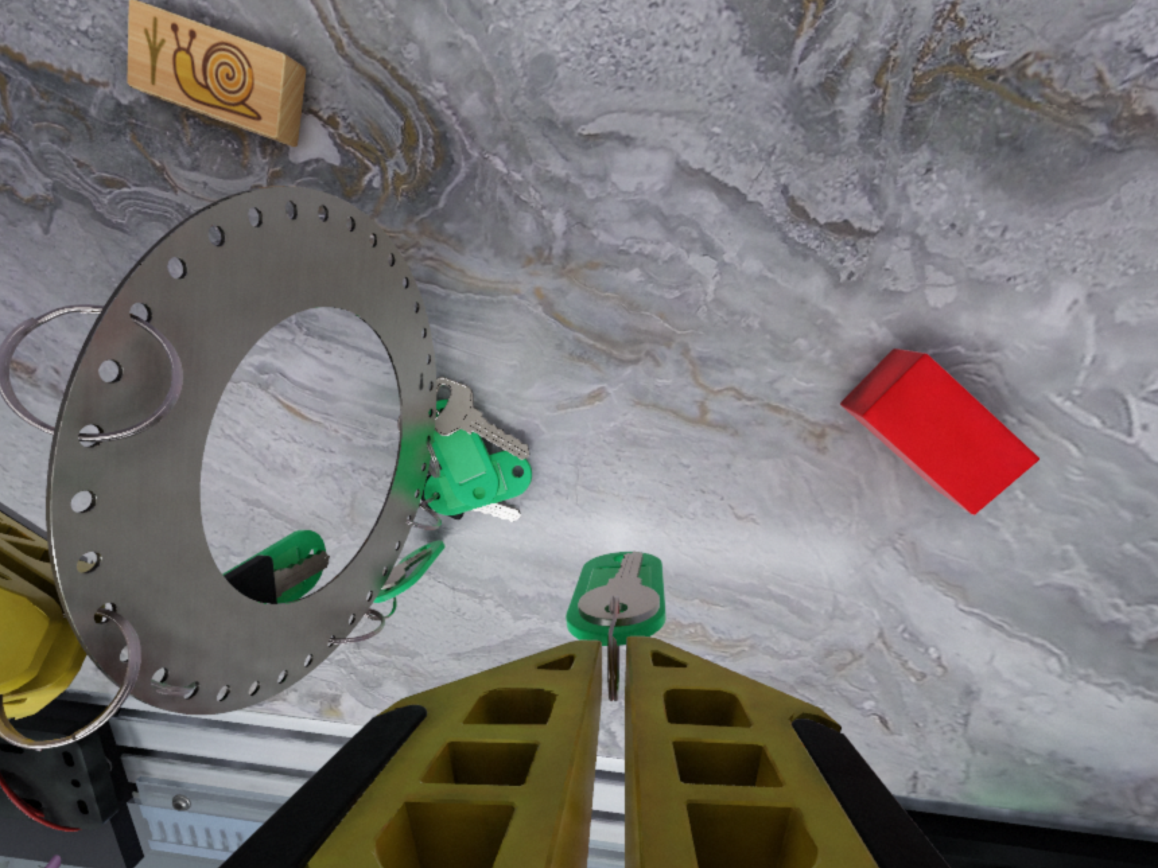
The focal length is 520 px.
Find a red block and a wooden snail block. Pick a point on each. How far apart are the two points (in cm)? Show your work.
Red block: at (927, 411), depth ≈ 19.0 cm
Wooden snail block: at (173, 66), depth ≈ 19.6 cm
Offset across the image ≈ 30.6 cm
Depth offset = 19.6 - 19.0 = 0.6 cm
Total distance = √(offset across the image² + depth offset²) = √(30.6² + 0.6²) = 30.6 cm
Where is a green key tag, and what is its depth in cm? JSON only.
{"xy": [607, 599], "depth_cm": 11.5}
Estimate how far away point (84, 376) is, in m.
0.085
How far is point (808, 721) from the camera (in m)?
0.065
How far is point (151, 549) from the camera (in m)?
0.103
